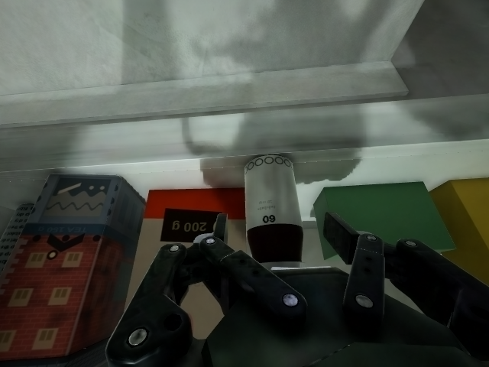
**Question:** Depth estimate for point (x=419, y=177), please. Report lengths in cm. Use a full sentence.
**Answer:** The distance from the camera to point (x=419, y=177) comes out to 23.6 cm.

**Question:** How far above or below the gripper's pointing line does point (x=10, y=185) sit in the in-hand camera? Report lengths in cm. Answer in a sentence.
**Answer:** In the gripper's frame, point (x=10, y=185) sits relative to its pointing line, up or down, at 1.0 cm up.

**Question:** So is point (x=419, y=177) left of the fingers, or right of them? Tell me briefly.
**Answer:** To grasp point (x=419, y=177), the jaws have to slide right.

**Question:** how far ahead of the gripper tips is point (x=107, y=134) along its axis
Report lengths in cm. Answer in a sentence.
**Answer:** Projected onto the approach axis, the distance from the fingertips to point (x=107, y=134) comes to 7.1 cm.

**Question:** How far should the end effector advance along its axis to be level with point (x=10, y=185)? Report lengths in cm. Answer in a sentence.
**Answer:** The approach depth from the fingertips to point (x=10, y=185) is about 7.2 cm.

**Question:** Which side of the fingers is point (x=10, y=185) on, and how far over? Report lengths in cm. Answer in a sentence.
**Answer:** For the fingers to line up with point (x=10, y=185), the hand should shift 28.7 cm to the left.

**Question:** How far do I shift left or right to line up with point (x=107, y=134)? Report lengths in cm. Answer in a sentence.
**Answer:** Compared with the fingertips, point (x=107, y=134) sits off to the side by 16.9 cm to the left.

